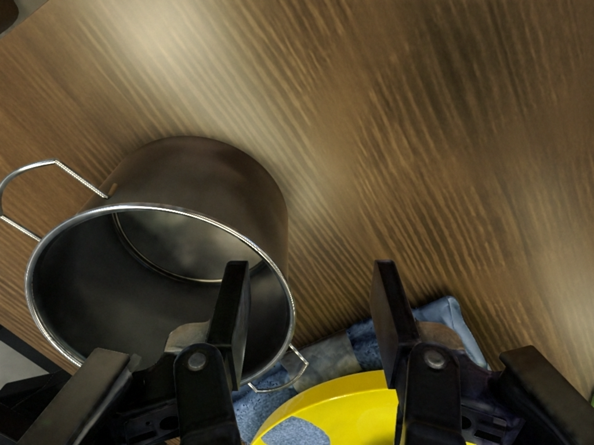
Operator: Please report the distance between the lens and the spot at pixel (x=439, y=149).
Robot: About 191 mm.
Operator: Could you estimate how far the spot at pixel (x=517, y=148) is from the camera?
Robot: About 191 mm.
Operator: Does the spot at pixel (x=339, y=35) lie farther from the camera than the spot at pixel (x=445, y=227)? (Y/N)
Robot: N.
